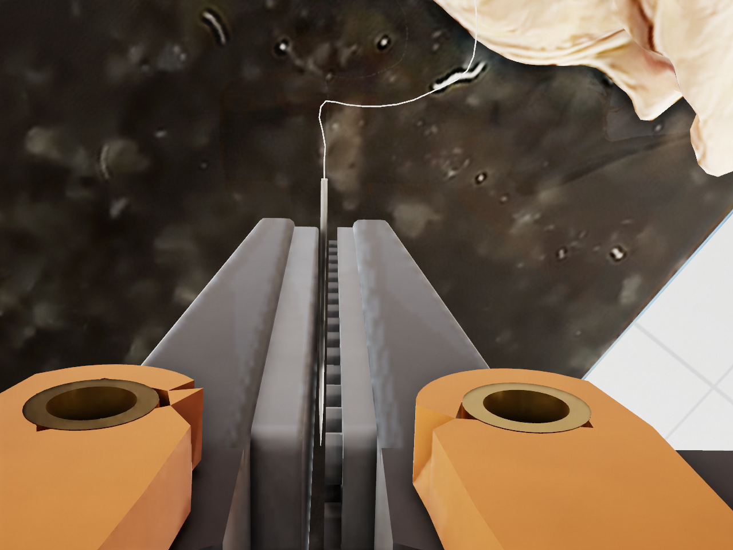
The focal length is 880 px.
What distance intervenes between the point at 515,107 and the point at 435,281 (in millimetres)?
37

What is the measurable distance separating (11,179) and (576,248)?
10.8 centimetres

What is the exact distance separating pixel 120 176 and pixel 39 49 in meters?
0.027

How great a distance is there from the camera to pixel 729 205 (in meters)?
0.171

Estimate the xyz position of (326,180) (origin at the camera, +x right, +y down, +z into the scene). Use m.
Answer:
(-0.005, -0.012, 0.109)

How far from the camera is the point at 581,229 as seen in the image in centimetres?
17.1

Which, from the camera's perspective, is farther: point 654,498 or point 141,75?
point 141,75

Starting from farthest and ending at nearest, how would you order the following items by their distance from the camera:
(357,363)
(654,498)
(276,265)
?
(276,265)
(357,363)
(654,498)

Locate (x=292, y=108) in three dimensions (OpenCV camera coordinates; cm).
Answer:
(-1.4, -3.1, 16.4)

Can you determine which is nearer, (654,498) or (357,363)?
(654,498)

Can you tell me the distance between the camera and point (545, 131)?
0.546ft

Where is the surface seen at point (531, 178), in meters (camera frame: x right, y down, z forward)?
(0.032, -0.018, 0.169)

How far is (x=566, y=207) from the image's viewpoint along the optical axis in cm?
17.0

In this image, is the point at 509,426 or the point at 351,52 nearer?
the point at 509,426

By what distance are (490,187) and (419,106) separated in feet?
0.068

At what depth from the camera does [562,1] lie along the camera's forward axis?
15.2cm

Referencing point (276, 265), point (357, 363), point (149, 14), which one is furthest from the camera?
point (149, 14)

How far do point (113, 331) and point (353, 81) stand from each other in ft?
0.221

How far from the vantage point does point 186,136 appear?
164 millimetres

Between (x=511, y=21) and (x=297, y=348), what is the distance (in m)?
0.105

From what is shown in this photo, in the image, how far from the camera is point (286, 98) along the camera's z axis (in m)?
0.163

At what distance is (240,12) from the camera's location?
15.9 centimetres

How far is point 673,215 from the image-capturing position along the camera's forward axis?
6.75 inches
